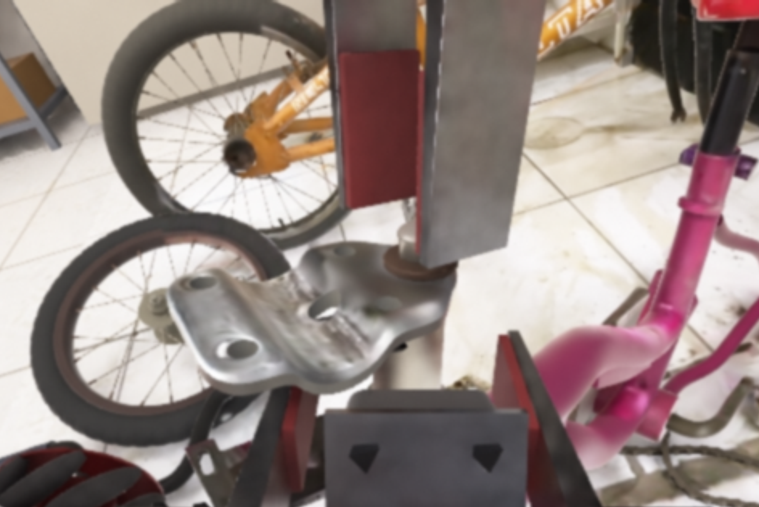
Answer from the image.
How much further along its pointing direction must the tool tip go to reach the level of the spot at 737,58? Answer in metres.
0.277 metres.
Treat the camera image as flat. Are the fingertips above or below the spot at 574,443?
Above.
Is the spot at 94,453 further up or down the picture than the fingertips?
Down.
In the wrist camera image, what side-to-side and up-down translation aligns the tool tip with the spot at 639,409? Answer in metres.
Right 0.231 metres, down 0.241 metres.
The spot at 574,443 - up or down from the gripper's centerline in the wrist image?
Down.
